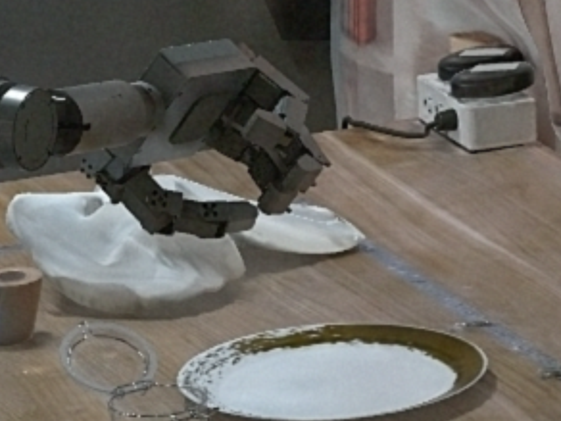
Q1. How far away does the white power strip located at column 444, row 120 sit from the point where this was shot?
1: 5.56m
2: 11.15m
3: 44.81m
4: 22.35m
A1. 1: 5.56m

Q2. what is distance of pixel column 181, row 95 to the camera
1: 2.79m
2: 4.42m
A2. 2: 4.42m

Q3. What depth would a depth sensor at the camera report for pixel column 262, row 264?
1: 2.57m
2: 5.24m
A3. 2: 5.24m

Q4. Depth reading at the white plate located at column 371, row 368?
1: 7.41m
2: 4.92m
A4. 2: 4.92m

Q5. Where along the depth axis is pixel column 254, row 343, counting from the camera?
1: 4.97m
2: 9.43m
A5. 1: 4.97m

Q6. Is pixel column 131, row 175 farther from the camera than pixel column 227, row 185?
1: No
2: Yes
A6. 1: No

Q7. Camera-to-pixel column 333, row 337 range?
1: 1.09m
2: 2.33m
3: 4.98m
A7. 3: 4.98m

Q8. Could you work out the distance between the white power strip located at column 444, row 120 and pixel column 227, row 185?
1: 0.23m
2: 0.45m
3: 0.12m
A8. 1: 0.23m

